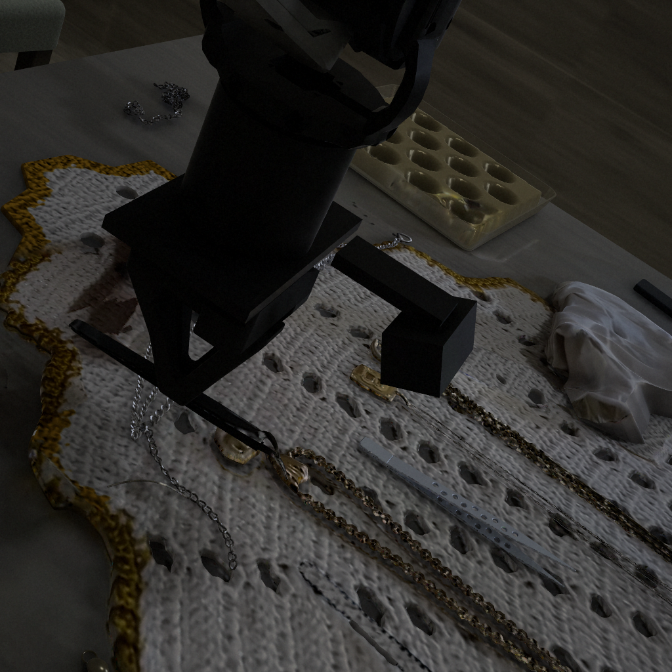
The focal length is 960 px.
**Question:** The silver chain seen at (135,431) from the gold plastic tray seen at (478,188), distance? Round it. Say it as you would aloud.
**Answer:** fifty-one centimetres

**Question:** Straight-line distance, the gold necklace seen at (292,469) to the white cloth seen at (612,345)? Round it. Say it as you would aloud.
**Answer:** thirty-two centimetres

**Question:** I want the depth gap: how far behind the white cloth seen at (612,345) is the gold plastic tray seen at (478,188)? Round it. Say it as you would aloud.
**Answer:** eighteen centimetres

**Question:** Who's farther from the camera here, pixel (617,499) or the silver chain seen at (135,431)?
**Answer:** pixel (617,499)

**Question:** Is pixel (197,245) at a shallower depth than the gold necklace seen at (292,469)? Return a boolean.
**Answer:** true

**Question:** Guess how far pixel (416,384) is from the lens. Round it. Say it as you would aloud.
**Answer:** thirty-six centimetres

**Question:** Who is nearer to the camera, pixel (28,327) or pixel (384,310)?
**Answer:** pixel (28,327)

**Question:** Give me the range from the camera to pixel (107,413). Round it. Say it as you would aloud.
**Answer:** fifty centimetres

